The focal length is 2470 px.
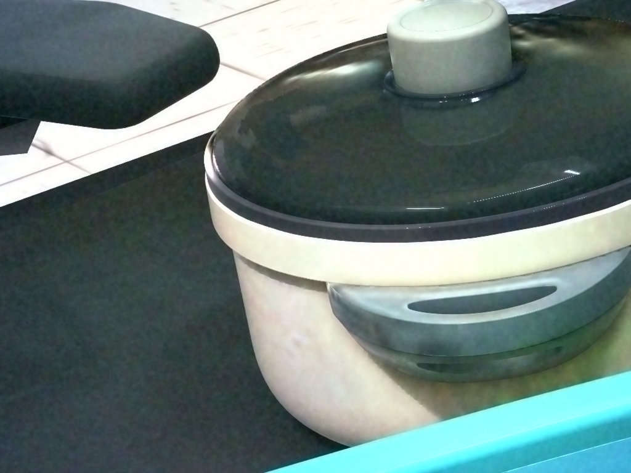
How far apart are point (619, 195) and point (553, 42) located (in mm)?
65

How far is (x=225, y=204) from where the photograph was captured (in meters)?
0.521

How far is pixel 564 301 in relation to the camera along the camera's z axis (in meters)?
0.477

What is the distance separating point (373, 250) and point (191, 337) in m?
0.121

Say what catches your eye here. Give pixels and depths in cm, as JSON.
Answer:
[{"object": "toy cookware", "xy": [503, 130], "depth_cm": 50.5}]

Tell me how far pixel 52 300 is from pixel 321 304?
0.478 ft

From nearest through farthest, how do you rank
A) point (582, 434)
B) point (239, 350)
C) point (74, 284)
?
point (582, 434)
point (239, 350)
point (74, 284)

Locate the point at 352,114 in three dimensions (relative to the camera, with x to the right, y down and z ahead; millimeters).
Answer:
(8, -26, 525)

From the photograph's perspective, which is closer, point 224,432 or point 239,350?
point 224,432

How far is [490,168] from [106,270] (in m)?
0.182

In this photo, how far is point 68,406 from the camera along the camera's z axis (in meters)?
0.578

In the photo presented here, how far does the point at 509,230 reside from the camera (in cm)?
48.7

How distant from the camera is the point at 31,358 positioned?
1.987 feet

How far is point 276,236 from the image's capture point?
0.505 m

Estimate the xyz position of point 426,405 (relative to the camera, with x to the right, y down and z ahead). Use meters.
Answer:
(0.023, 0.035, 0.507)

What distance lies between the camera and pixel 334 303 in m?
0.500

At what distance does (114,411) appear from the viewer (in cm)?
57.2

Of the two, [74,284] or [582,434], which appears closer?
[582,434]
